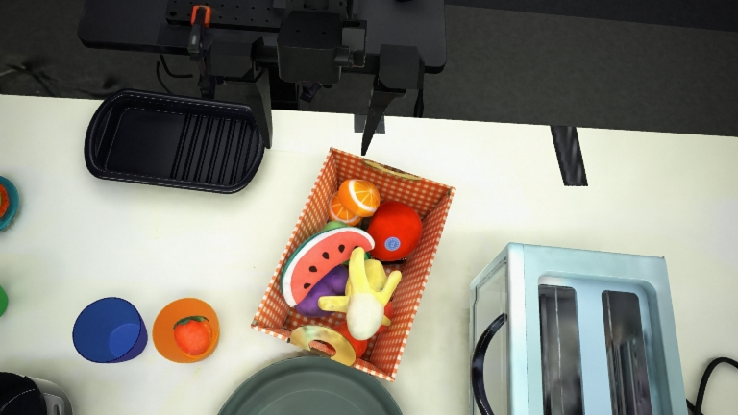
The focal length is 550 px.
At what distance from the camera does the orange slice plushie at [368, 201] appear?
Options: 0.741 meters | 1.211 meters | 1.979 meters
0.741 meters
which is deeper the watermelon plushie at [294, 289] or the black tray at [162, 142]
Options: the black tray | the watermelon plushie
the black tray
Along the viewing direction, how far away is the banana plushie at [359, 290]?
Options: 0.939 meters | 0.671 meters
0.671 meters
